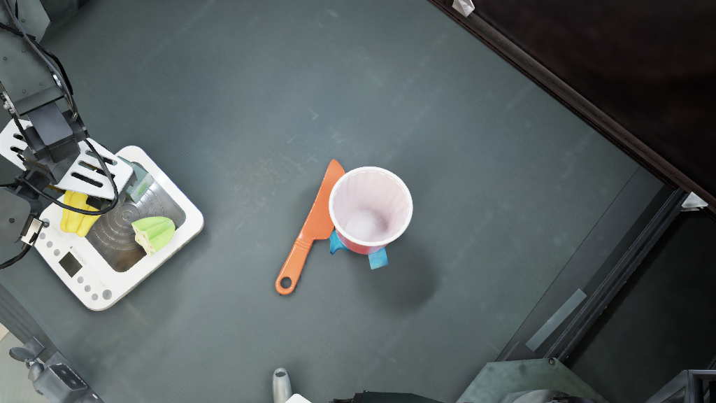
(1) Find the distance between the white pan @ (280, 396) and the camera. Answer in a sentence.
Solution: In camera coordinates, the white pan @ (280, 396) has a depth of 34.2 in.
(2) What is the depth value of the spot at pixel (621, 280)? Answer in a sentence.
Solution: The image puts the spot at pixel (621, 280) at a depth of 37.7 in.
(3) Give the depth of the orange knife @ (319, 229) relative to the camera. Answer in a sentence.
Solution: In camera coordinates, the orange knife @ (319, 229) has a depth of 38.2 in.
